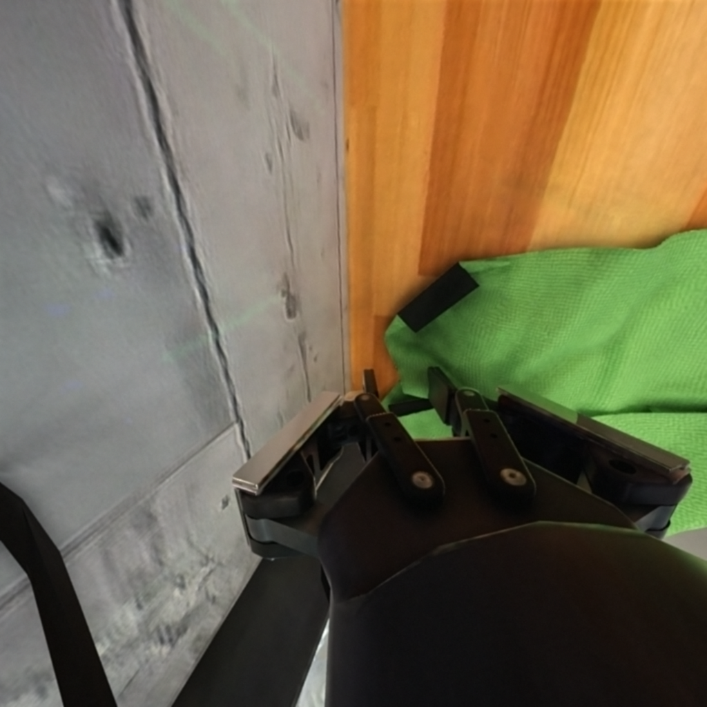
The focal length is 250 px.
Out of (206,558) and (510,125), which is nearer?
(206,558)

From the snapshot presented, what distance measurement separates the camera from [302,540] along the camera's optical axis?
0.07 meters

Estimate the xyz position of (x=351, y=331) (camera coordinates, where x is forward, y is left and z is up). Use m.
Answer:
(0.204, 0.001, 0.018)

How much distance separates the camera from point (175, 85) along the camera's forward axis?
66 millimetres

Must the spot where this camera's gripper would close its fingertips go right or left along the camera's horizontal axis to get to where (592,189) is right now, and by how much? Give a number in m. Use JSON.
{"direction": "right", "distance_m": 0.086}

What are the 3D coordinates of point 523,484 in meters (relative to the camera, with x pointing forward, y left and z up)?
(0.067, -0.046, -0.035)

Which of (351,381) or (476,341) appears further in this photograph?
(351,381)

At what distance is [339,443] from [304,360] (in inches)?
2.14

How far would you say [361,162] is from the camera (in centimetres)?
15.2

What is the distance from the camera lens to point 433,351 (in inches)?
6.97

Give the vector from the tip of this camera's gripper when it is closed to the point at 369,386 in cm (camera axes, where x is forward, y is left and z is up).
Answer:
(-3.1, 2.3, -0.1)

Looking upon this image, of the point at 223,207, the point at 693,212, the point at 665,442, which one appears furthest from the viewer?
the point at 665,442

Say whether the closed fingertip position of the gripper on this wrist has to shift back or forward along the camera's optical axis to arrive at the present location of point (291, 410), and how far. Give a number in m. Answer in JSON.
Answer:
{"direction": "back", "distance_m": 0.025}

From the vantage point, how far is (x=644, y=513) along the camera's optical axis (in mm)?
71

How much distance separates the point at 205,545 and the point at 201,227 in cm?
12.0

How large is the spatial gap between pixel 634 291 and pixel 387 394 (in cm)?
15.6

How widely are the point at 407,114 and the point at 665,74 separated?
105mm

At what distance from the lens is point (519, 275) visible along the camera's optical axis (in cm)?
14.3

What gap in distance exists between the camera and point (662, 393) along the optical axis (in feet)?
0.47

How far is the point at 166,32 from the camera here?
0.06 metres

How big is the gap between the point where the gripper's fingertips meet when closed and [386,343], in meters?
0.03

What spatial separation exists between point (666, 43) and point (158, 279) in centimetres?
20.7

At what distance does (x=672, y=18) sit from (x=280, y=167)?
16.2 centimetres

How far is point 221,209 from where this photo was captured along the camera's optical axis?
84 mm

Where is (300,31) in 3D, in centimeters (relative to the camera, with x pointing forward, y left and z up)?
(10.3, 2.2, 13.3)

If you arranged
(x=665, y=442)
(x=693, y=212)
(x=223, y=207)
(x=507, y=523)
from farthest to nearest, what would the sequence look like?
(x=665, y=442) > (x=693, y=212) > (x=223, y=207) > (x=507, y=523)
